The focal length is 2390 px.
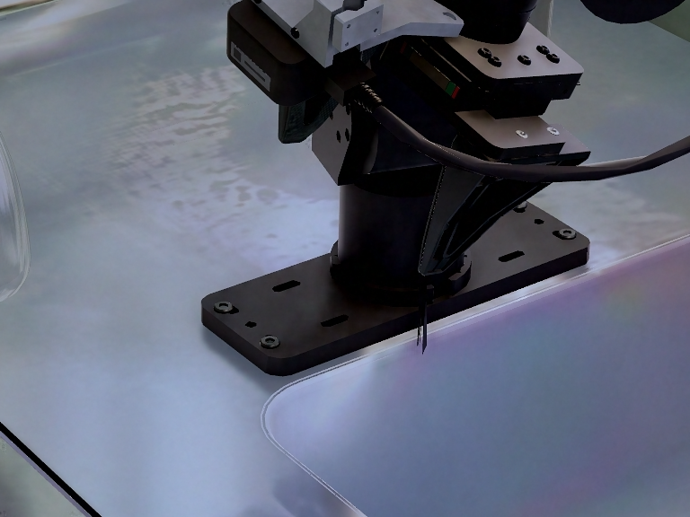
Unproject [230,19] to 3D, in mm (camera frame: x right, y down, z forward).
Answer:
(-44, -92, 922)

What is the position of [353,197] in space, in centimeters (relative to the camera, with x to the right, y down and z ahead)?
(0.4, -2.9, 114.2)

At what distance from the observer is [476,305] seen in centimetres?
117.5

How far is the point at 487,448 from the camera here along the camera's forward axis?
3.956 feet

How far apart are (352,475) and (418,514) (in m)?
0.056

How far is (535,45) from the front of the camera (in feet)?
3.189

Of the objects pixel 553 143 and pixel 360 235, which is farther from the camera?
pixel 360 235

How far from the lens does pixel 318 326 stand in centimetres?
113.6

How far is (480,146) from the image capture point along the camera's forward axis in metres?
0.929

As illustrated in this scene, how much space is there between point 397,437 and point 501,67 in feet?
0.918

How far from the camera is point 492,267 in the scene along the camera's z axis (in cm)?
118.8

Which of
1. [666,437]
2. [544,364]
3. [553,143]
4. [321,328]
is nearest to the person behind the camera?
[553,143]

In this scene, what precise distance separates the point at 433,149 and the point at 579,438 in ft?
1.290

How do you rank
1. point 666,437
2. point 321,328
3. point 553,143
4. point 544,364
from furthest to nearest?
point 666,437 → point 544,364 → point 321,328 → point 553,143

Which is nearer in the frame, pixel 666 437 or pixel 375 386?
pixel 375 386

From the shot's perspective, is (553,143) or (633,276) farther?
(633,276)

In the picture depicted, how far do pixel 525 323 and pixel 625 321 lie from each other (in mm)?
72

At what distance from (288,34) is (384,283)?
26.2 centimetres

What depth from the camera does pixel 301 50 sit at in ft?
2.988

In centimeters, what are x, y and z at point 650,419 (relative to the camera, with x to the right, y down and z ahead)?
(16.4, 8.6, 127.6)

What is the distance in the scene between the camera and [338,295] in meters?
1.162

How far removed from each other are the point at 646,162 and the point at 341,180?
27.1 centimetres

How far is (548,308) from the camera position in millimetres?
1193
